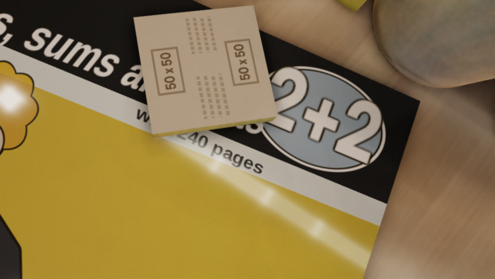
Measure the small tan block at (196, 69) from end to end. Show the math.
Physical size: about 5.0 cm
Edge pixels: (143, 77), (265, 60)
Size in pixels = sqrt((265 - 143)^2 + (77 - 60)^2) = 123 px
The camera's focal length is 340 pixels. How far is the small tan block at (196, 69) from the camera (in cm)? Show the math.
Distance from the camera = focal length * physical size / size in pixels = 340 * 5.0 / 123 = 13.8 cm
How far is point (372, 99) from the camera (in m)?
0.16
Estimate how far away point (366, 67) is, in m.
0.17
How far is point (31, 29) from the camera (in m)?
0.14
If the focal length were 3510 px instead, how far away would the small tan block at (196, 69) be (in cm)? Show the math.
Distance from the camera = focal length * physical size / size in pixels = 3510 * 5.0 / 123 = 142.7 cm
